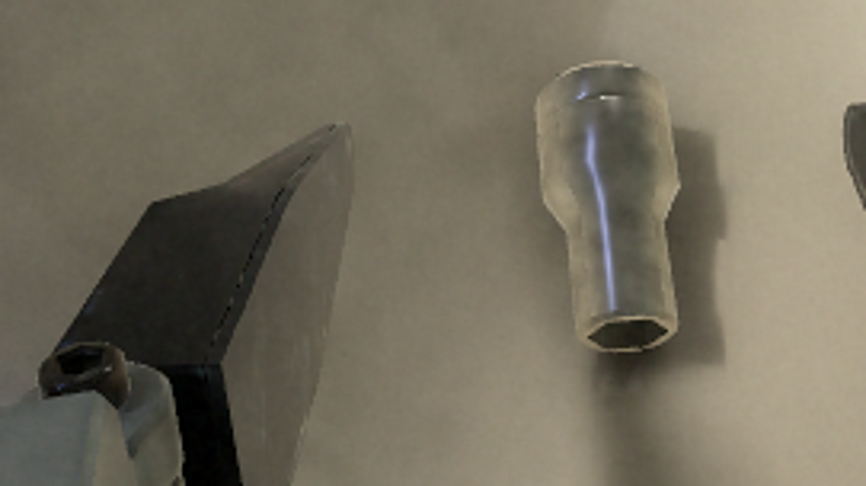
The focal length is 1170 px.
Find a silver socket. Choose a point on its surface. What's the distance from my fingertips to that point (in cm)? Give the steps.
Where the fingertips would meet: at (597, 130), depth ≈ 14.0 cm
Silver socket: at (618, 273), depth ≈ 16.5 cm
Ahead = object depth − fingertip depth = 16.5 − 14.0 = 2.5 cm
Right of the fingertips ≈ 0.4 cm
Down from the fingertips ≈ 2.0 cm
Straight-line distance = √(ahead² + right² + down²) = √(2.5² + 0.4² + 2.0²) = 3.2 cm
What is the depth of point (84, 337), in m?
0.08
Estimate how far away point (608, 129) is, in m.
0.17
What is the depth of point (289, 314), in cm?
10.0
